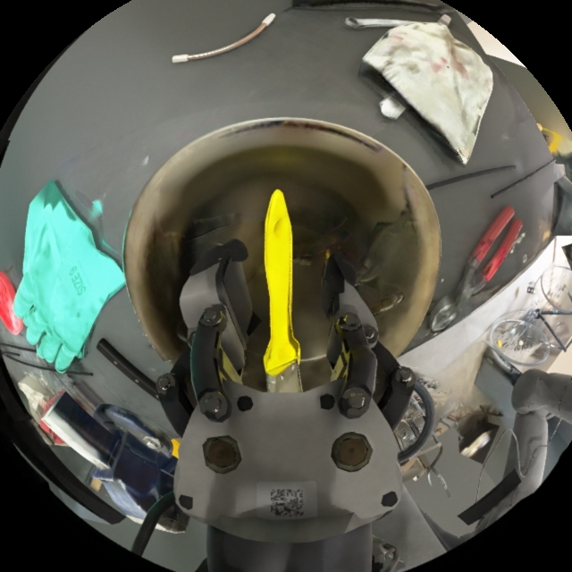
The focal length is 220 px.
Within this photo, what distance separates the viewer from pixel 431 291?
0.386 ft

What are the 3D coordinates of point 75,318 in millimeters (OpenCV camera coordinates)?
(-232, 36, 168)

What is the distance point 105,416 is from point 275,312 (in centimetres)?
32.7

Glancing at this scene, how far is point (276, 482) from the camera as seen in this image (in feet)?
0.152

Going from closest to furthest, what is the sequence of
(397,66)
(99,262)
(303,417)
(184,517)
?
(303,417), (397,66), (99,262), (184,517)

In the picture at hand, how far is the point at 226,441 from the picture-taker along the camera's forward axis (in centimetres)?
5.5

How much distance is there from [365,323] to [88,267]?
0.233 meters

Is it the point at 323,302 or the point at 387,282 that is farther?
the point at 387,282

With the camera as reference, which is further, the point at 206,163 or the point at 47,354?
the point at 47,354

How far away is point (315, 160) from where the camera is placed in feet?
0.371

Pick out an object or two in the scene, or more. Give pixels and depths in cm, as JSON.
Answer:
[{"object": "green rubber glove", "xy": [57, 283], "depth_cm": 14.8}, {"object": "curved cable", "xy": [174, 58], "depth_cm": 9.6}, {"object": "red handled cutter", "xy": [466, 287], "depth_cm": 18.7}, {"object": "stained cream rag", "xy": [409, 66], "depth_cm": 9.0}, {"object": "yellow paintbrush", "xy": [280, 357], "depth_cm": 14.6}]

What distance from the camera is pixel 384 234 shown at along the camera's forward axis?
0.141m

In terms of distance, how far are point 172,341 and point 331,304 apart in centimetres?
10.8

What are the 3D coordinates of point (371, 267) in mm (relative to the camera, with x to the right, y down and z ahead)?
(68, -15, 170)

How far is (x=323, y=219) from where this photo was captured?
16.1 centimetres

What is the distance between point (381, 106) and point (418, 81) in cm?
4.0

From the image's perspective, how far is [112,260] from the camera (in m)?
0.155

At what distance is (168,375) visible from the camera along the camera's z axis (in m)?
0.075
